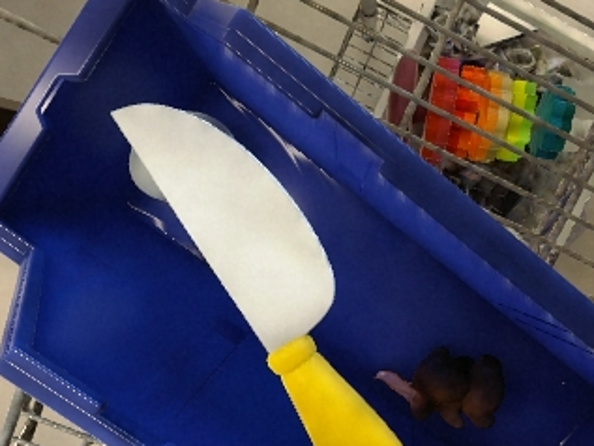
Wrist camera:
The distance between the lens and the brown toy at (x=424, y=394) is 240 millimetres.
How much farther point (x=139, y=169) is than the toy knife at (x=192, y=158) from the camera: 121 millimetres.
In the comparison between point (x=411, y=325) and point (x=308, y=392), the closer to the camera is point (x=308, y=392).
Relative to the camera, point (x=497, y=308) sits at a depth of 254 millimetres.
From where the picture was taken, point (x=518, y=27) is about 250 millimetres away.
In the real scene, the toy knife at (x=192, y=158) and the brown toy at (x=424, y=394) are separated by 190 millimetres, point to point.
For point (x=311, y=302) versus point (x=98, y=10), the deeper object is point (x=98, y=10).
